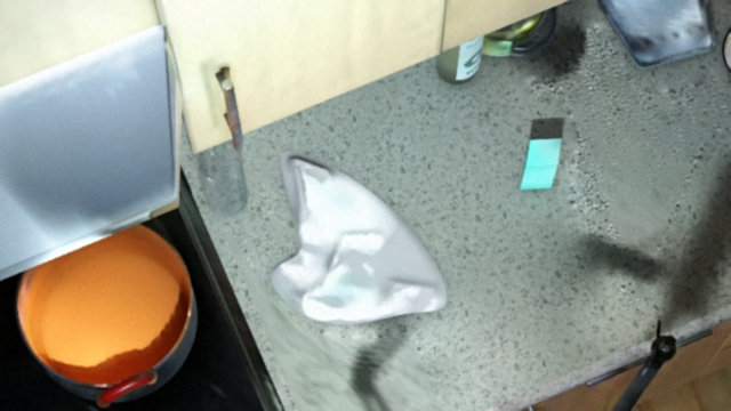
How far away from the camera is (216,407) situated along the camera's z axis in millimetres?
2825

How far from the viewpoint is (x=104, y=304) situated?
9.364 ft

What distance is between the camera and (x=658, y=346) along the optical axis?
2501mm

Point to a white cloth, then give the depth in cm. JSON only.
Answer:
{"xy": [342, 268], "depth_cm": 292.2}

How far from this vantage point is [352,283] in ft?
9.570

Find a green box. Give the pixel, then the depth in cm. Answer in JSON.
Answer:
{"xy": [541, 163], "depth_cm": 285.5}

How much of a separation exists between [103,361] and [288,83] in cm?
71.4

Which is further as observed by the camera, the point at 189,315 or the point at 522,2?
the point at 189,315

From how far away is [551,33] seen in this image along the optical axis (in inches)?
117.91

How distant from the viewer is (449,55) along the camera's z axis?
2.898 m

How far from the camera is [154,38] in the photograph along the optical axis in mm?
1985

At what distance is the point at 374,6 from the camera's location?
216.5 centimetres

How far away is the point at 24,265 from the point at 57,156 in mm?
123

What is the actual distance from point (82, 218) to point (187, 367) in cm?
83.4

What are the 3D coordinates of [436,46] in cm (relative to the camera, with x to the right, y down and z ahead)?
(8.2, -18.3, 236.3)

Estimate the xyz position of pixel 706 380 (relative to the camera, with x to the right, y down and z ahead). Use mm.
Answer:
(625, 322, 3770)

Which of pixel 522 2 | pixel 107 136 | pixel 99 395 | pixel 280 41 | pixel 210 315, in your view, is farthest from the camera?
pixel 210 315

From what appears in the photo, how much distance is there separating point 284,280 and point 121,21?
40.44 inches

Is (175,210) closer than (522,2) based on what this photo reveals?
No
